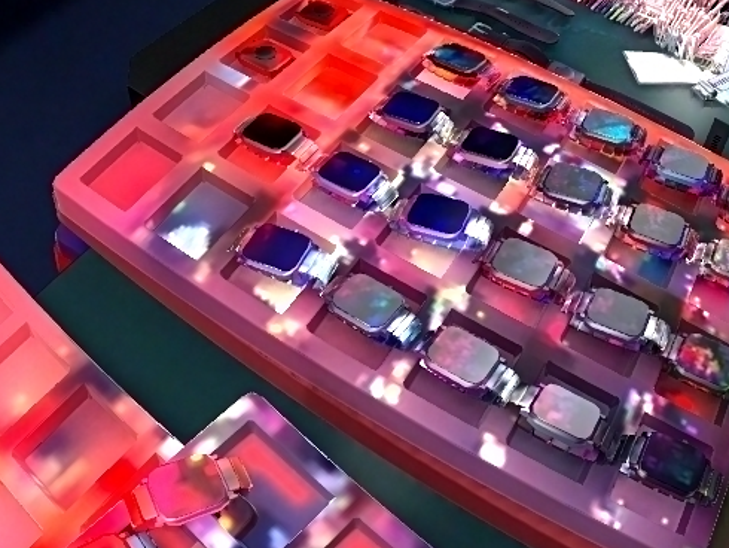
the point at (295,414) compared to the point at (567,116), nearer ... the point at (295,414)
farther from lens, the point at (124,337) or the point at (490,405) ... the point at (124,337)
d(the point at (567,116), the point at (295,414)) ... 31.9 cm
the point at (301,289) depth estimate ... 48.7 cm
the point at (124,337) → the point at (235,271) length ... 10.1 cm
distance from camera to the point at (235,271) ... 49.1 cm
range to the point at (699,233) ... 51.4 cm
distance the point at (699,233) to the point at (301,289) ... 30.3 cm
